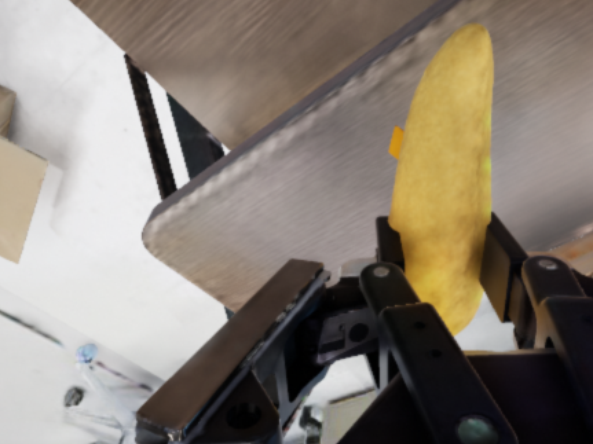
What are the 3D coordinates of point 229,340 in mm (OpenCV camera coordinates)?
(-13, 24, 97)

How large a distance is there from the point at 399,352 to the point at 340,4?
259 mm

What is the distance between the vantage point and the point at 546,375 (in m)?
0.087

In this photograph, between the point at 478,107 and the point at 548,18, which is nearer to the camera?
the point at 478,107

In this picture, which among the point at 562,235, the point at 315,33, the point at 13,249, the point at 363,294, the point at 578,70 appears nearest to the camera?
the point at 363,294

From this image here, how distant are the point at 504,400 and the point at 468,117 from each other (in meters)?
0.076

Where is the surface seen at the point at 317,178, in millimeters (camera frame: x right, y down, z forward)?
(10, -20, 222)

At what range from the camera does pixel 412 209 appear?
0.144 metres

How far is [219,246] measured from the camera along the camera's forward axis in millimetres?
257

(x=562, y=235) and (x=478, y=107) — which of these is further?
(x=562, y=235)

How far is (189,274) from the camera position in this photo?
27.4 centimetres

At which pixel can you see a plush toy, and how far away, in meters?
(445,237), 0.144 meters

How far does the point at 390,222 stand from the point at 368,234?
0.088 m

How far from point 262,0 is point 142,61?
0.306 ft

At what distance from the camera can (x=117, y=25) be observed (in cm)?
31.9

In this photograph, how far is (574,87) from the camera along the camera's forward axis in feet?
0.594

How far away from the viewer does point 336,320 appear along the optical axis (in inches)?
4.67

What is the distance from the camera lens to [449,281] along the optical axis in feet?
0.500
